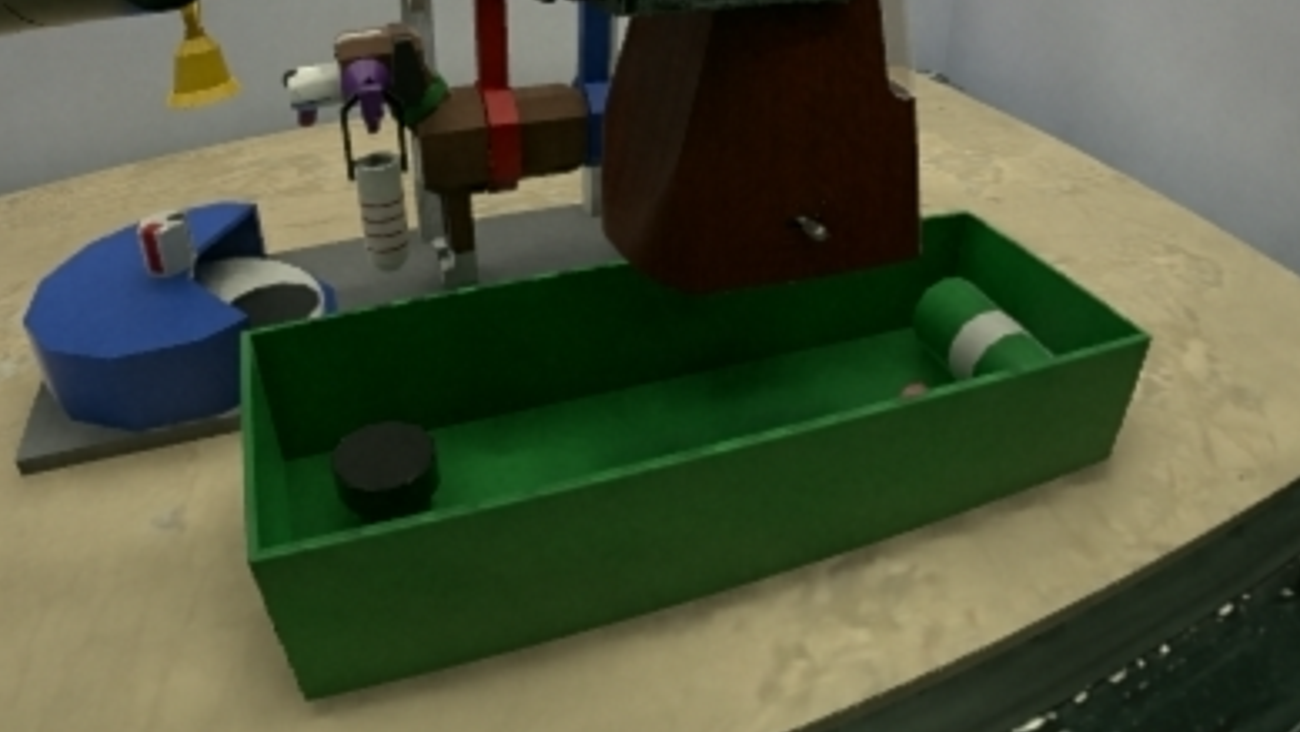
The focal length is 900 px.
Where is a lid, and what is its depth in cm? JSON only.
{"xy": [406, 482], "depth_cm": 32.9}
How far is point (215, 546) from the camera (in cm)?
33.9
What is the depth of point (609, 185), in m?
0.336
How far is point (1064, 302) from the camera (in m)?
0.401
